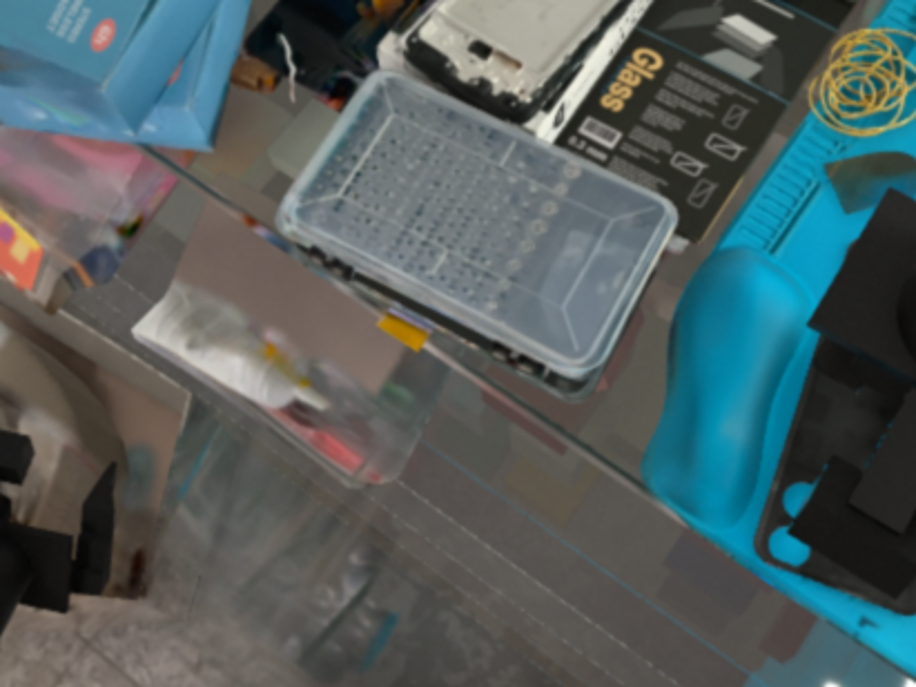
Operator: The black glass protector box at pixel column 747, row 34 to the plastic organizer box at pixel column 493, row 226, how far?
Options: 19 centimetres | 7 centimetres | 12 centimetres | 5 centimetres
Robot: 19 centimetres
Operator: I need the length of the plastic organizer box at pixel column 493, row 226.
Options: 17 centimetres | 31 centimetres | 58 centimetres | 9 centimetres
Robot: 17 centimetres
Operator: What distance is the black glass protector box at pixel column 747, row 34 from the camera at?
Options: 134 centimetres | 65 centimetres | 31 centimetres
Robot: 65 centimetres
Operator: The plastic organizer box at pixel column 493, row 226 — how wide is it in reality?
Options: 18 centimetres | 12 centimetres
Robot: 12 centimetres
